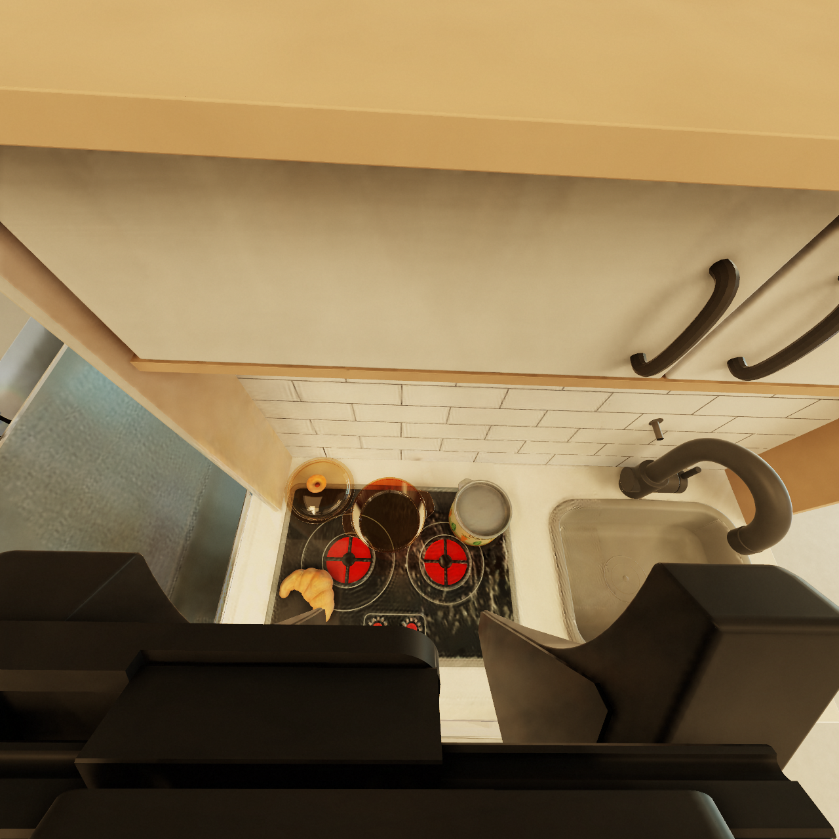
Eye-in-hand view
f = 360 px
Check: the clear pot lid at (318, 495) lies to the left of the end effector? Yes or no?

yes

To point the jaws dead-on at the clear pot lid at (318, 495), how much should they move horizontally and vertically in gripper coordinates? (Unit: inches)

4.4 left, 4.7 down

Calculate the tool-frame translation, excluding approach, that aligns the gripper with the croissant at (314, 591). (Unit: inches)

4.0 left, 7.2 down

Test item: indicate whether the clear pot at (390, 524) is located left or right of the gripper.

left

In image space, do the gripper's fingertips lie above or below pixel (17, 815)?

above

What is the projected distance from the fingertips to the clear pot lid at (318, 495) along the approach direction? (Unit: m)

0.272

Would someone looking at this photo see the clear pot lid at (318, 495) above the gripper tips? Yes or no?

yes

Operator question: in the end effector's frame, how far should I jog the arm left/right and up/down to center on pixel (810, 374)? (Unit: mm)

227 right, 78 up

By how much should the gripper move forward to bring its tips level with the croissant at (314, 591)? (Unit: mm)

186

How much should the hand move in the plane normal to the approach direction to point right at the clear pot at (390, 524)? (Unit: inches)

1.0 left, 6.1 down

